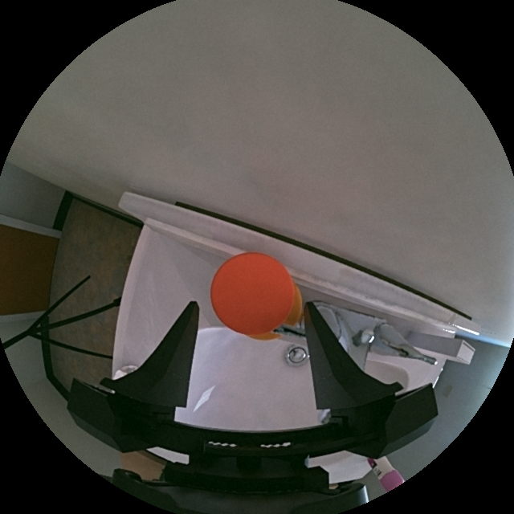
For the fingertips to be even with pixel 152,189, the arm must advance 0.089 metres.
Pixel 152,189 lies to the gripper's left.
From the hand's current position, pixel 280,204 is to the right.
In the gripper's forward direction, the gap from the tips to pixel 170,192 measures 0.078 metres.
